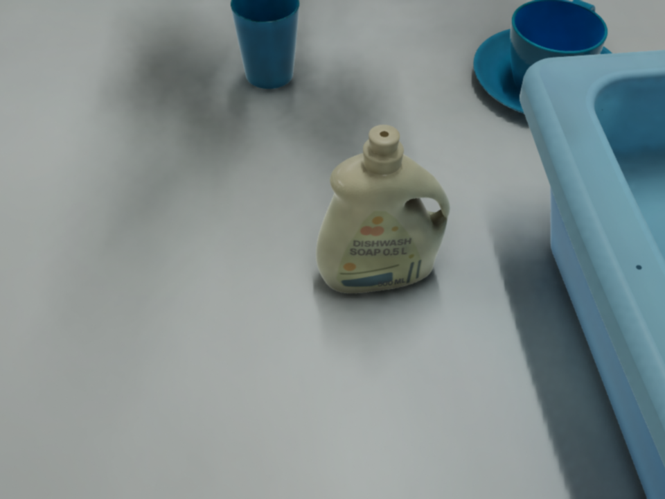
Check whether the blue cup near x=264, y=18 lies at a greater depth than the cream bottle near x=359, y=224. Return a boolean. Answer: true
What's the distance to the surface at x=275, y=204 from the camera position? Answer: I'd say 18.7 inches.
How far from the blue cup near x=264, y=18 is the cream bottle near x=359, y=224? Answer: 8.2 inches or so.
How far is the surface at x=231, y=171 from the surface at x=225, y=81? Answer: They're about 3.3 inches apart.
what's the real distance the surface at x=275, y=204 to the surface at x=409, y=359 Answer: Around 4.9 inches.
What's the range from the camera to the surface at x=225, y=81? Answer: Its depth is about 21.6 inches.
Looking at this photo, what's the depth of the surface at x=32, y=239? Answer: Close to 18.0 inches.
Camera distance of the surface at x=231, y=171? Answer: I'd estimate 19.4 inches.
